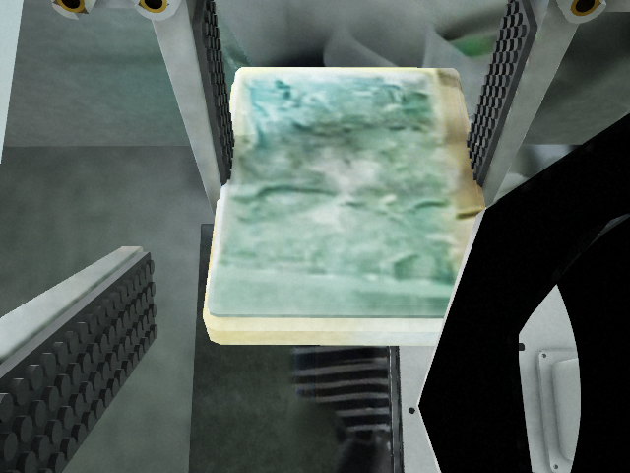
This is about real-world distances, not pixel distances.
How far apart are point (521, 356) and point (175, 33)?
900mm

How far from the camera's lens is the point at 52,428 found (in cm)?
8.0

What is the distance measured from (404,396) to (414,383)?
0.026 m

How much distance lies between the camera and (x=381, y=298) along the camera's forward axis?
17.0 centimetres

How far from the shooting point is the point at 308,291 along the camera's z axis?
17.1cm

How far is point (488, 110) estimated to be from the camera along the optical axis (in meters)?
0.178

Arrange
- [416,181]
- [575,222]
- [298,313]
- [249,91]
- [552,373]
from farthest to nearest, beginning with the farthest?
[552,373] → [249,91] → [416,181] → [298,313] → [575,222]

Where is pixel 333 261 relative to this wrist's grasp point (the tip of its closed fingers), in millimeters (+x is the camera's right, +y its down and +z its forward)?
(-6, -2, 27)

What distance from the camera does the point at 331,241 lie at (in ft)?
0.593

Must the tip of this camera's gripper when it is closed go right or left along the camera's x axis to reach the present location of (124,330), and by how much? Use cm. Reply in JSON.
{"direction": "left", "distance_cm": 4.7}

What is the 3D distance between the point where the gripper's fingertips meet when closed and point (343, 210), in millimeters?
42

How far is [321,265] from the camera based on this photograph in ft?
0.578

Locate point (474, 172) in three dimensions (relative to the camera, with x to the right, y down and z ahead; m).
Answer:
(0.051, -0.020, 0.193)

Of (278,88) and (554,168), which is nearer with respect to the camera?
(554,168)

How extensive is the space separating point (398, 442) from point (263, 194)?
36.68 inches

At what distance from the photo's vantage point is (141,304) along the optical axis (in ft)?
0.399

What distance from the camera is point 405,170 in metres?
0.197

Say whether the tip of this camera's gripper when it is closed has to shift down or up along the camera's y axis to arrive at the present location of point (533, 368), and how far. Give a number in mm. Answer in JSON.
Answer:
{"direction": "down", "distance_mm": 192}

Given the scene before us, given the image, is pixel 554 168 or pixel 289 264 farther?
pixel 289 264

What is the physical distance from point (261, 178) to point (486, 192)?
7.2cm

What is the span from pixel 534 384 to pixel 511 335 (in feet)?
3.265

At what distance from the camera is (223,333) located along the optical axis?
17.4 centimetres

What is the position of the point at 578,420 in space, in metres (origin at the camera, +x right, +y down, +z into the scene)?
(0.358, 0.250, 0.831)

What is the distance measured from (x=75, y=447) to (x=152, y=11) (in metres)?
0.095

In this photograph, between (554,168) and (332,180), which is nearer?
(554,168)

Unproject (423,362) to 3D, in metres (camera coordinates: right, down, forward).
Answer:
(0.168, 0.193, 0.940)

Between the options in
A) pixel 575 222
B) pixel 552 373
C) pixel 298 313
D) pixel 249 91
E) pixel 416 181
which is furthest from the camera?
pixel 552 373
